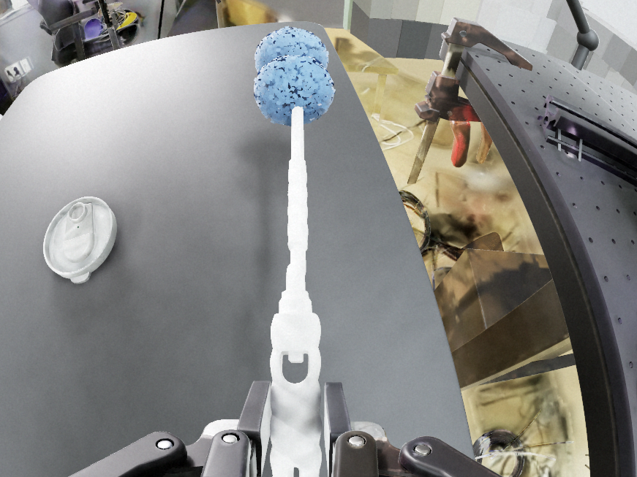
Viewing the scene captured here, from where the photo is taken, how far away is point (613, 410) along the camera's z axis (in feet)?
0.432

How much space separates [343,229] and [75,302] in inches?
10.17

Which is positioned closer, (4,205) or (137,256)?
(137,256)

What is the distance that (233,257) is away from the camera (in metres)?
0.280

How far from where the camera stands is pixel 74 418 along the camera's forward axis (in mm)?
189

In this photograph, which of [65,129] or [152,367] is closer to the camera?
[152,367]

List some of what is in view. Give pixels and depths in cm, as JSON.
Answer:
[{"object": "tumbler lid", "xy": [76, 231], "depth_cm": 27.2}]

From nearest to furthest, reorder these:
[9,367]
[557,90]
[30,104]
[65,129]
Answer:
[9,367]
[557,90]
[65,129]
[30,104]

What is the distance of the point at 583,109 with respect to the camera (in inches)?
11.24

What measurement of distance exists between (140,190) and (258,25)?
46.4cm

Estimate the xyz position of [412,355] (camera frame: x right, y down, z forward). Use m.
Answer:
(0.072, 0.089, 0.239)

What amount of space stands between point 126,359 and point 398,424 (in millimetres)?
214

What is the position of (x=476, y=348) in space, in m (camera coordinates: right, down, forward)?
(0.270, 0.185, 0.505)

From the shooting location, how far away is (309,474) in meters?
0.109

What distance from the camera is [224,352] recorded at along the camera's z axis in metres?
0.234

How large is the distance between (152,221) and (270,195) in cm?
11.9

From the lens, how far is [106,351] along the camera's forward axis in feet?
0.737

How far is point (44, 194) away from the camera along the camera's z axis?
1.040 ft
